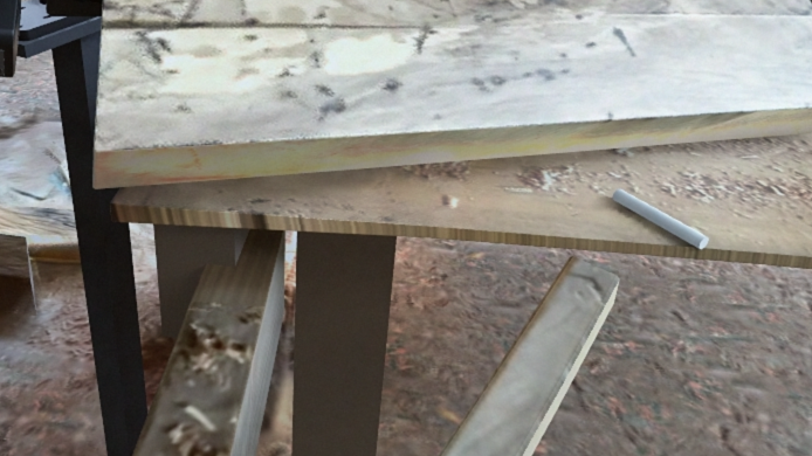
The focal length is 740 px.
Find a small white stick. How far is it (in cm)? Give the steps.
Pixel: (682, 233)
Edges: (614, 192), (706, 244)
Size in the image = √((706 − 614)² + (244 − 192)²) = 106 px
True size ≈ 6.1 cm
Distance = focal length × true size / size in the image = 740 × 6.1 / 106 = 42.6 cm
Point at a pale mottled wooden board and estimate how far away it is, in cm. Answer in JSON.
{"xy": [470, 20], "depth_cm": 43.1}
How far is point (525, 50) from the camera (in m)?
0.43
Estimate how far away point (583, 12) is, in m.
0.46
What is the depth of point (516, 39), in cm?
43.6
